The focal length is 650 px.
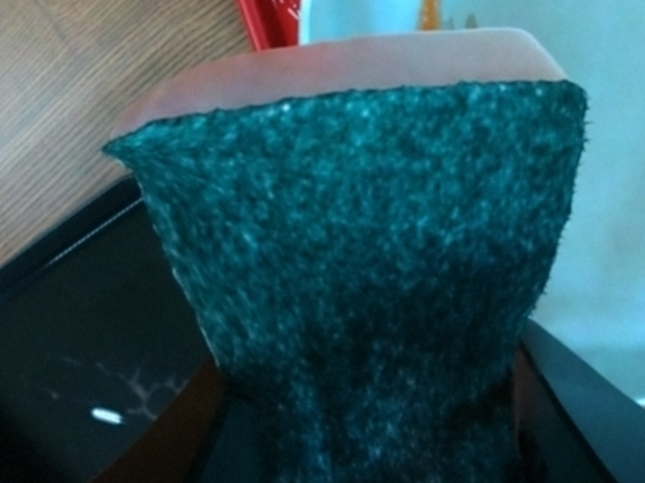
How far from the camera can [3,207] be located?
26.7 cm

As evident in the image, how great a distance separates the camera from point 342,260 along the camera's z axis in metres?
0.071

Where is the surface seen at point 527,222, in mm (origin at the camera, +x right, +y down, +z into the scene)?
(22, -2, 69)

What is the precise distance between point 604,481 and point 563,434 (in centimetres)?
1.2

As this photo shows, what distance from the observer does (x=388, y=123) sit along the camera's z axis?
0.061m

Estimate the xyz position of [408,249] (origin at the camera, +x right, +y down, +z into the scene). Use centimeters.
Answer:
(0.9, 0.1, 7.0)

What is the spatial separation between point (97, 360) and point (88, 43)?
0.139 m

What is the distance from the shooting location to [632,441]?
5.4cm

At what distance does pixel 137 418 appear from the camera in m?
0.292

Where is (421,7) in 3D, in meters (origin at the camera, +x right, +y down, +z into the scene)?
(0.023, -0.054, 0.141)

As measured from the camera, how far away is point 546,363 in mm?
75

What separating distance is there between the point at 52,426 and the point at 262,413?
259 millimetres

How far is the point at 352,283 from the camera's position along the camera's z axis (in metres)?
0.072

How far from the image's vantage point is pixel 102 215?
25.2 centimetres

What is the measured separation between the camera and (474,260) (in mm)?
71
